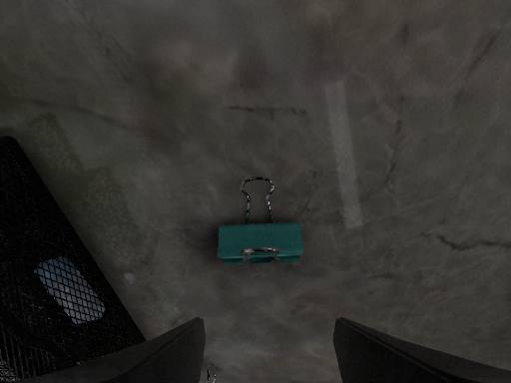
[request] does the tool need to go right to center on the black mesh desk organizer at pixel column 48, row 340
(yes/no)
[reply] no
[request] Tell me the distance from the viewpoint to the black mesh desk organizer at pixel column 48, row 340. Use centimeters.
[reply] 16.7 cm
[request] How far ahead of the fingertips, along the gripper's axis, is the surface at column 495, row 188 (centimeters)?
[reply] 9.3 cm
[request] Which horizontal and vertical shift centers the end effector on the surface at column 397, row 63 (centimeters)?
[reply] 6.5 cm to the right; 7.4 cm up
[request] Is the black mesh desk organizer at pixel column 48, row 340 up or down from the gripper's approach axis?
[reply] down
